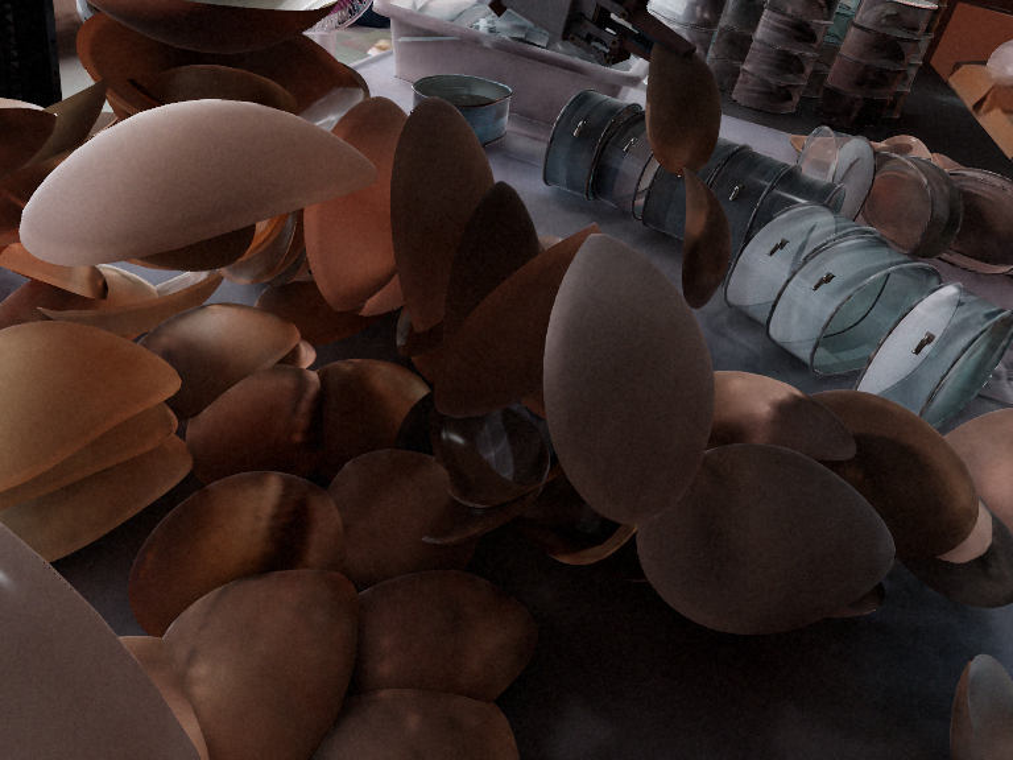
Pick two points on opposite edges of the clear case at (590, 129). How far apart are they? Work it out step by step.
True span ≈ 12.4 cm
Endpoints: (561, 188), (608, 96)
Span in pixels = sqrt((608 - 561)^2 + (188 - 96)^2) = 103 px
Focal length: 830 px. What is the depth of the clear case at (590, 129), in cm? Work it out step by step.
Depth = focal length * true span / span in pixels = 830 * 12.4 / 103 = 99.9 cm
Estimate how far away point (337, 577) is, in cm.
41.9
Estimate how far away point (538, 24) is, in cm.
81.2
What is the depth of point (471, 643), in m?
0.391
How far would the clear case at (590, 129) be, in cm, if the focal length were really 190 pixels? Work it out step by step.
Depth = focal length * true span / span in pixels = 190 * 12.4 / 103 = 22.9 cm
